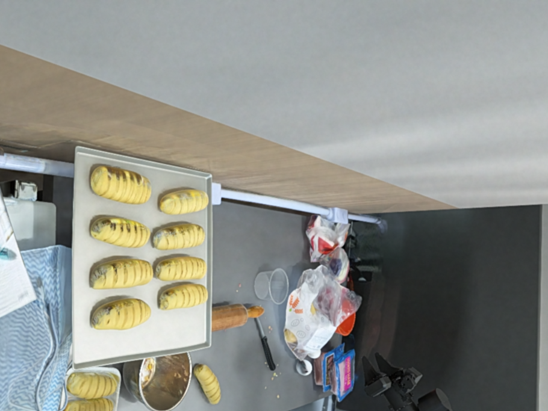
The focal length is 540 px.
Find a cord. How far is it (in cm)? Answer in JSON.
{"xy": [46, 369], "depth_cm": 87.3}
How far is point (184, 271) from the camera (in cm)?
108.1
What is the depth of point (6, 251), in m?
0.765
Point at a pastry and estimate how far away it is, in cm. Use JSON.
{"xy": [94, 408], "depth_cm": 108.0}
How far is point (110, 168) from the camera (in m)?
0.948
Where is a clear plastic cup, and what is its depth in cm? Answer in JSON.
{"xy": [269, 288], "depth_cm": 154.1}
